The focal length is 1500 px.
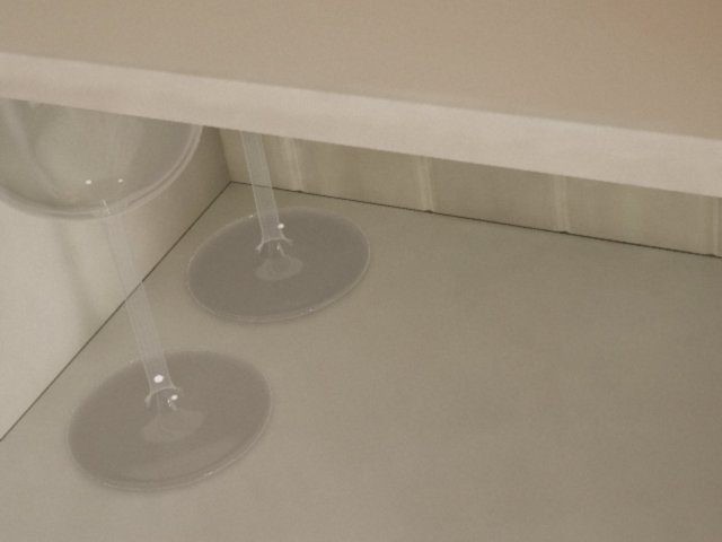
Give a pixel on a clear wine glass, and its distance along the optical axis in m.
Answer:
[200,409], 0.592 m

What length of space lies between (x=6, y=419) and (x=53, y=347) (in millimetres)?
38

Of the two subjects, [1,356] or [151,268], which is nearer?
[1,356]

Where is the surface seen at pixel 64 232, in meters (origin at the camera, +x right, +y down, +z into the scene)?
(-0.122, -0.016, 0.619)

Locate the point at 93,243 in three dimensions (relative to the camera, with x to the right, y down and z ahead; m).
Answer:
(-0.114, -0.012, 0.637)

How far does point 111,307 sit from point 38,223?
0.068 meters

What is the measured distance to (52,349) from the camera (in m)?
0.624

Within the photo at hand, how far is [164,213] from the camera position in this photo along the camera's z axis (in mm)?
683

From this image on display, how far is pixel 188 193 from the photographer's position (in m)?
0.699

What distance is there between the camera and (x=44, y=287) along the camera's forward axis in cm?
61.2

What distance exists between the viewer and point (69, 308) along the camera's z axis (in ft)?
2.066

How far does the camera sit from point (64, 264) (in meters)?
0.622

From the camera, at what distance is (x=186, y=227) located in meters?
0.702

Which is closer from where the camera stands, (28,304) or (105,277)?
(28,304)

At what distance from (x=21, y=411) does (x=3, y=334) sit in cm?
3.7

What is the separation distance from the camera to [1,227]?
58.2 cm

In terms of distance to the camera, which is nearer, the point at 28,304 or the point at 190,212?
the point at 28,304

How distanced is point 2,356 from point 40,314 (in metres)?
0.026
